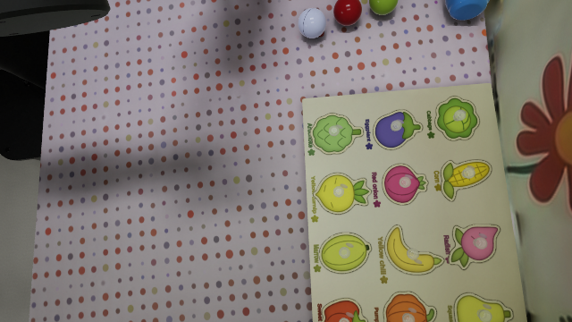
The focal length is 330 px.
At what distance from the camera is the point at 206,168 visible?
0.41 m

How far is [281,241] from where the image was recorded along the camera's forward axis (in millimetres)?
388

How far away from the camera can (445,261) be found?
1.188ft

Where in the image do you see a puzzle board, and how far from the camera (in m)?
(425, 150), 0.384 m

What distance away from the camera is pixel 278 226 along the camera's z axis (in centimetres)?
39.1

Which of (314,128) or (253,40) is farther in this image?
(253,40)

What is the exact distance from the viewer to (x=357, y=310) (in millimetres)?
361

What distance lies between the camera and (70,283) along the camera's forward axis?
0.40 metres

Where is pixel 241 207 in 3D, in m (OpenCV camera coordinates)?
(-0.053, 0.057, 0.399)

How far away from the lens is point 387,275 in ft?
1.20

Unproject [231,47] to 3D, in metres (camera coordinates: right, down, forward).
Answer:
(-0.071, -0.149, 0.437)

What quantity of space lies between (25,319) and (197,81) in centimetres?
124.9

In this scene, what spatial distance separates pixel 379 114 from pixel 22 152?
34.32 inches

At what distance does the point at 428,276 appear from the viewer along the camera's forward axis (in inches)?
14.21

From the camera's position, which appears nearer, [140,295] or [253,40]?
[140,295]

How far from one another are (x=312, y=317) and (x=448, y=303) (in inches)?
5.80

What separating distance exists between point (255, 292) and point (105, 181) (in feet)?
0.77

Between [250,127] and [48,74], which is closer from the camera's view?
[250,127]
